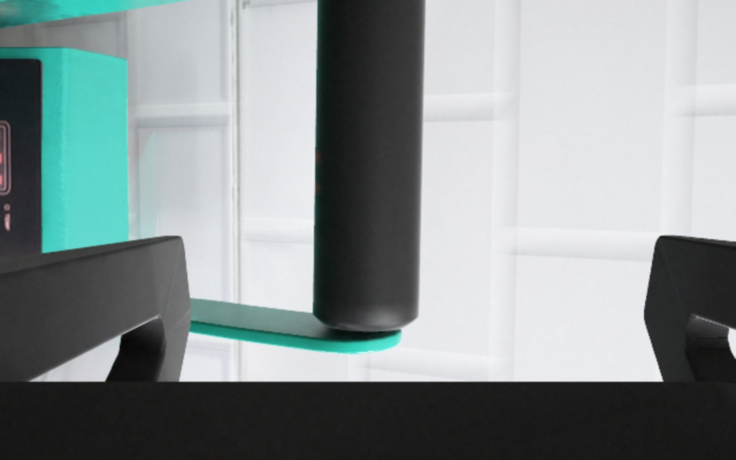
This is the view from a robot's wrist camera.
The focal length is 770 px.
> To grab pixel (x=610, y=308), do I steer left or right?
Right
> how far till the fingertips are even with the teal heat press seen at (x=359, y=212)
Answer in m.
Roughly 0.064 metres
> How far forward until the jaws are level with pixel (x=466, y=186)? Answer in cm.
Roughly 32.1 centimetres
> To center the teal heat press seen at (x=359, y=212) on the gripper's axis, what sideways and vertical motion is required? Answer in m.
Left 0.010 metres / down 0.017 metres
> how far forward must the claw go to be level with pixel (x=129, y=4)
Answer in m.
Roughly 0.149 metres
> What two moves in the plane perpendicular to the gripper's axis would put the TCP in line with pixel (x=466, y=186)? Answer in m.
Right 0.050 metres / down 0.110 metres
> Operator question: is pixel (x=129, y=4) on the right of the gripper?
Nope
